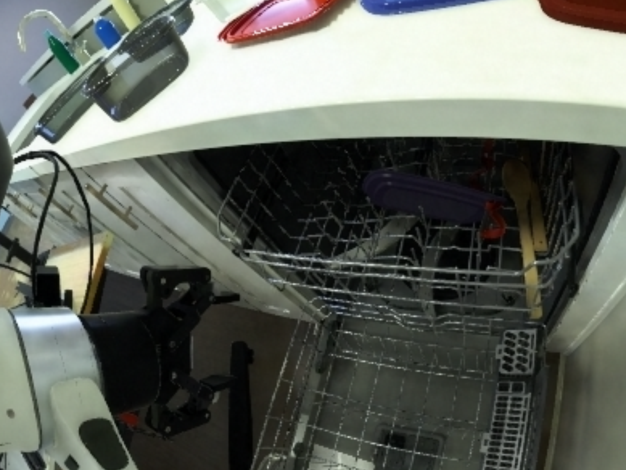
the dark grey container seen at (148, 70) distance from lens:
0.400m
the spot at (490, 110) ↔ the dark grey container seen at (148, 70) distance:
0.404m
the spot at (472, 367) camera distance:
0.779m
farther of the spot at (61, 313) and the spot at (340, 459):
the spot at (340, 459)
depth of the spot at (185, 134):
0.360m
